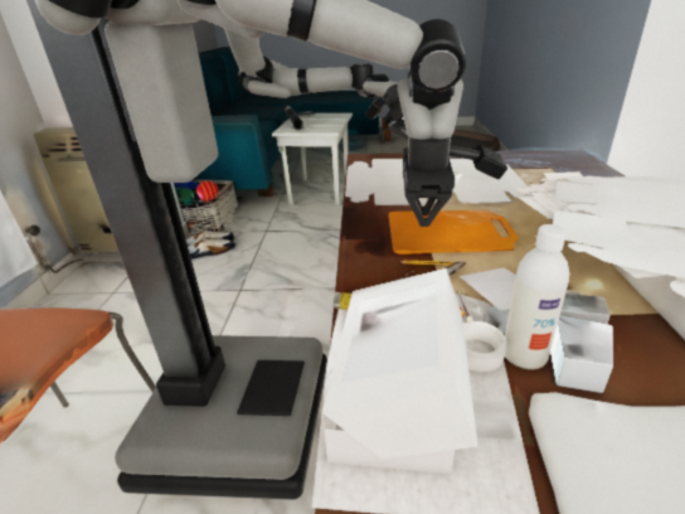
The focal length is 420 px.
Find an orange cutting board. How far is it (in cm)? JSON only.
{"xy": [447, 234], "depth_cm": 79.4}
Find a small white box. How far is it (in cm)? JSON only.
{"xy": [576, 369], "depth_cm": 46.0}
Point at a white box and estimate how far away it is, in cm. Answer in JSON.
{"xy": [388, 368], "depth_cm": 37.8}
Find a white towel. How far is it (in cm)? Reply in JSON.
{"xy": [492, 470], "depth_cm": 38.8}
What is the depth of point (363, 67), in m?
1.099
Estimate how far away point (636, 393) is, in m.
0.468
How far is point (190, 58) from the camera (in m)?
0.813
